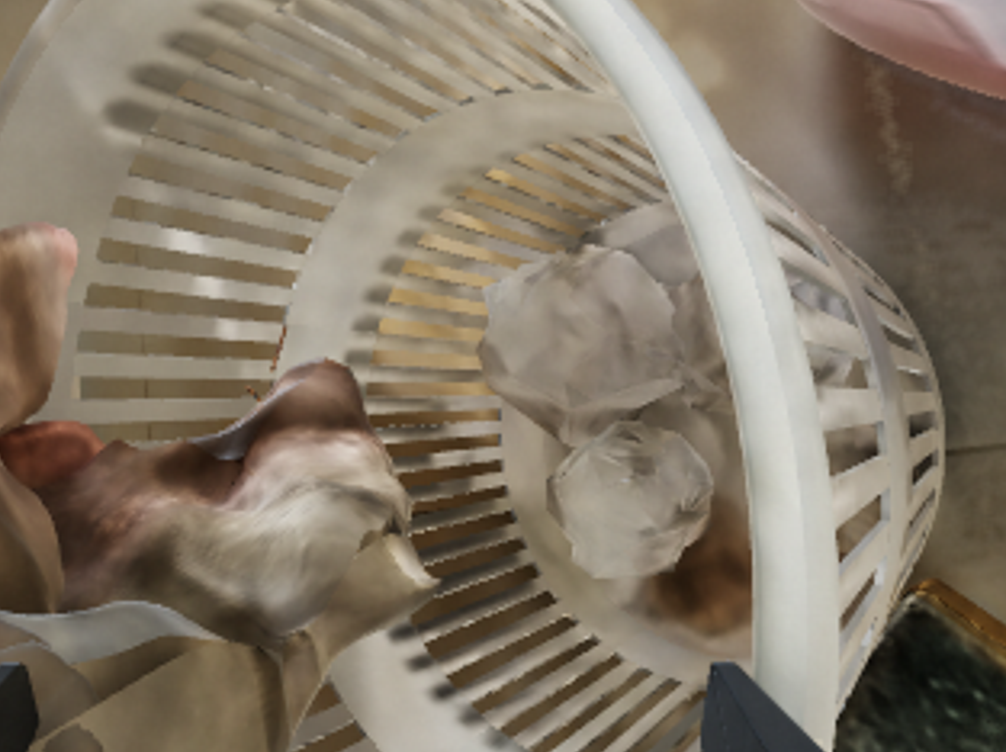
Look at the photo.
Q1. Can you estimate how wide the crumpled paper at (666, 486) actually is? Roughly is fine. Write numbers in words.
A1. Six centimetres.

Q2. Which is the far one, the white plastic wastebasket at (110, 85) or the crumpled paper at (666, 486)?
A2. The crumpled paper.

